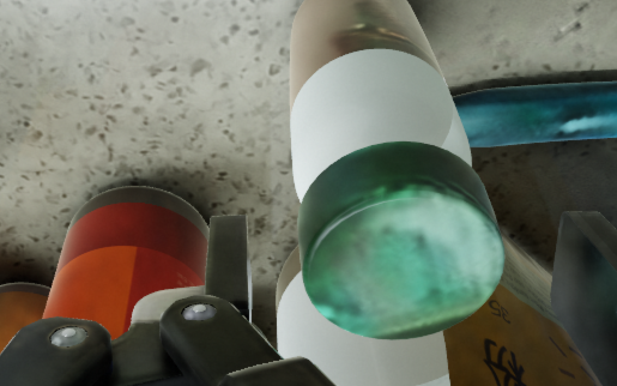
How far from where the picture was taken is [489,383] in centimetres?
22.2

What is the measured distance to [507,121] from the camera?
0.268m

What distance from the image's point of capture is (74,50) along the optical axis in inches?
10.13

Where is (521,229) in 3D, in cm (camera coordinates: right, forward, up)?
(7.9, 31.5, -1.4)

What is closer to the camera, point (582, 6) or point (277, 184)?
point (582, 6)

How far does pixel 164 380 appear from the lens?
114 mm

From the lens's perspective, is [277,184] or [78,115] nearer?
[78,115]

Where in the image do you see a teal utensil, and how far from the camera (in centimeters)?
(580, 103), 26.7 centimeters

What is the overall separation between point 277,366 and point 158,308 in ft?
0.121

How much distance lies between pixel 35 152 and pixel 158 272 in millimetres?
67

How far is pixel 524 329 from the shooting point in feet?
0.839

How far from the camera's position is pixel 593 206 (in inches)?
12.20

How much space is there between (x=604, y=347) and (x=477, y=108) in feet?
0.431

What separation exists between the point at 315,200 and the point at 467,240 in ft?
0.101

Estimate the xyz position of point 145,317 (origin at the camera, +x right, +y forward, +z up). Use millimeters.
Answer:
(-26, 128, -20)

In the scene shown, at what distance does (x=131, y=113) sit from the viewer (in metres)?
0.273

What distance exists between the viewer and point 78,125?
0.274 m

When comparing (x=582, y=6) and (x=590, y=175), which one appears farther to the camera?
(x=590, y=175)
